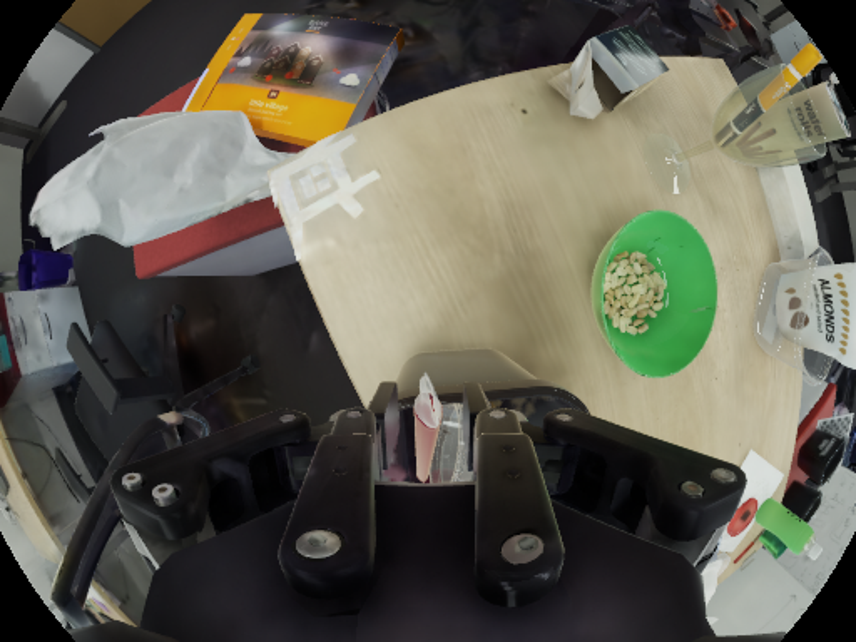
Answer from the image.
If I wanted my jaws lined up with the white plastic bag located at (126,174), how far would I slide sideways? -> left: 34.1 centimeters
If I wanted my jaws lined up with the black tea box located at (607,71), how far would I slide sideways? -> right: 18.0 centimeters
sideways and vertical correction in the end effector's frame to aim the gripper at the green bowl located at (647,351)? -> right: 23.2 centimeters, down: 1.4 centimeters
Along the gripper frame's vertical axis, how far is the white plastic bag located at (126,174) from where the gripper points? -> up: 18.9 centimeters
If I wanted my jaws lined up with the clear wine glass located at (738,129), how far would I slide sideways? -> right: 25.6 centimeters
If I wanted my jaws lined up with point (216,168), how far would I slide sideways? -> left: 28.0 centimeters
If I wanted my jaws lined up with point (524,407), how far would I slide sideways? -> right: 8.3 centimeters
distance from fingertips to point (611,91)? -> 40.1 centimeters
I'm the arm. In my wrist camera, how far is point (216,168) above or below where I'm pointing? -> up: 21.6 centimeters
